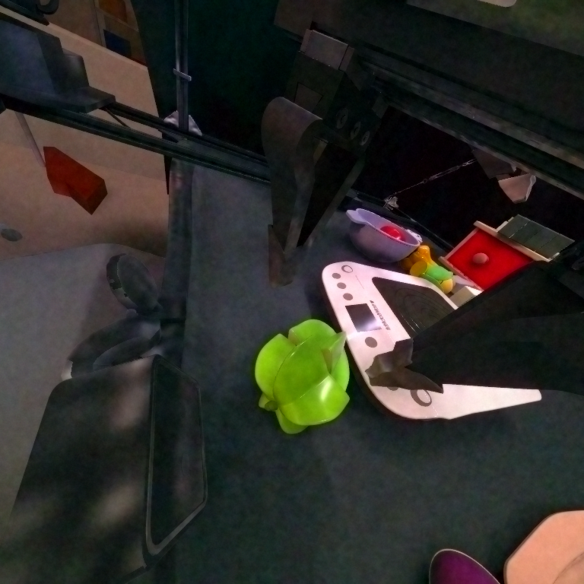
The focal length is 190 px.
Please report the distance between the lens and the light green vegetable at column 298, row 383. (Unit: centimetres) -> 8.8 cm
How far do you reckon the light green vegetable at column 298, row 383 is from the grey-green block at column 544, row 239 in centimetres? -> 52.6 cm
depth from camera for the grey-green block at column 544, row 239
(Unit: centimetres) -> 33.7 cm
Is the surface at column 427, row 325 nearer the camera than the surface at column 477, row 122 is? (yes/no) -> No
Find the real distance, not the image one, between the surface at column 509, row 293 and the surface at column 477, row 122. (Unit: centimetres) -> 5.8 cm
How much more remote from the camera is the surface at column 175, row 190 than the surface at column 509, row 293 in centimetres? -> 19.1 cm
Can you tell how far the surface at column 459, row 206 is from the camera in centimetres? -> 59.8 cm
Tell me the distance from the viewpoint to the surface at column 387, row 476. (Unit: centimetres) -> 11.1 cm
